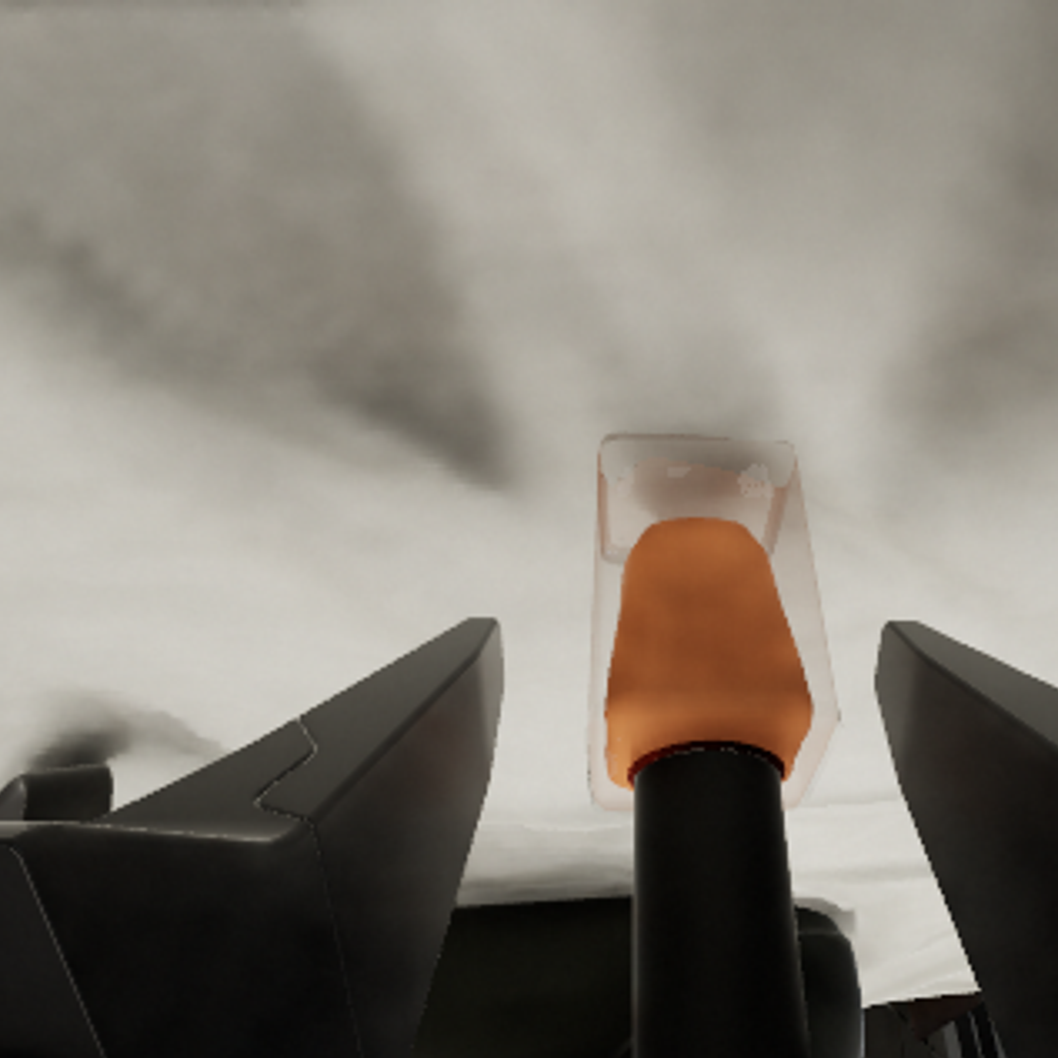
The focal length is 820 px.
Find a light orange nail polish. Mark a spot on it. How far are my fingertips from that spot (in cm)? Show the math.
Where the fingertips would meet: at (691, 658), depth ≈ 11.0 cm
Light orange nail polish: at (682, 632), depth ≈ 9.1 cm
Ahead = object depth − fingertip depth = 9.1 − 11.0 = -1.9 cm
Right of the fingertips ≈ -0.2 cm
Down from the fingertips ≈ -0.4 cm
Total distance = √(ahead² + right² + down²) = √((-1.9)² + (-0.2)² + (-0.4)²) = 2.0 cm
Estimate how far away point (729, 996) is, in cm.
7.4
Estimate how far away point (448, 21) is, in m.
0.074
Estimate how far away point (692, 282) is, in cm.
9.5
